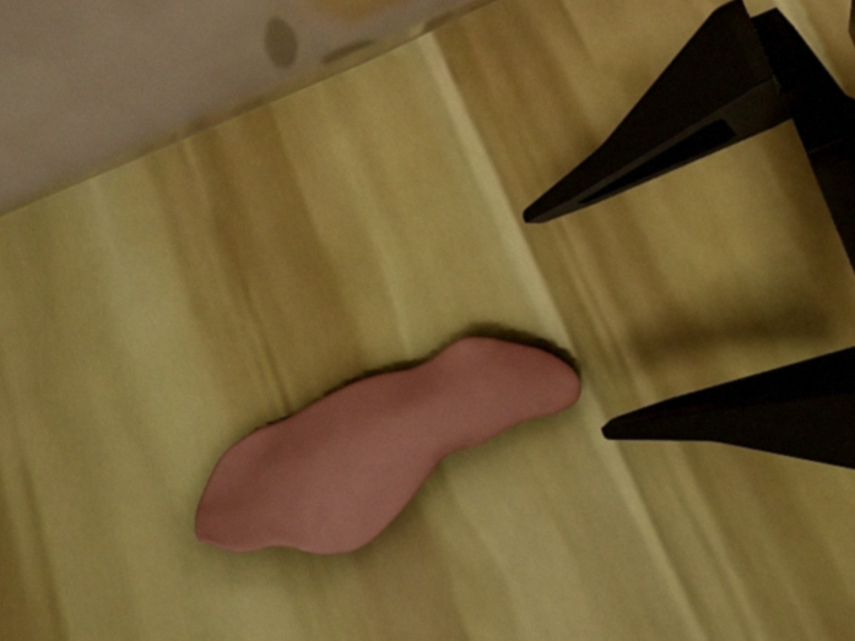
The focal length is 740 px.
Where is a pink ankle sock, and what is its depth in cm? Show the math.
Location: (285, 482)
Opposite edges: (201, 541), (564, 362)
Apparent size = sqrt((564 - 201)^2 + (541 - 362)^2) = 405 px
True size ≈ 14.9 cm
Depth = focal length * true size / apparent size = 740 * 14.9 / 405 = 27.2 cm
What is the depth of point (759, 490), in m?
0.272
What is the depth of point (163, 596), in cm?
29.1
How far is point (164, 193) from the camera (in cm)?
32.6
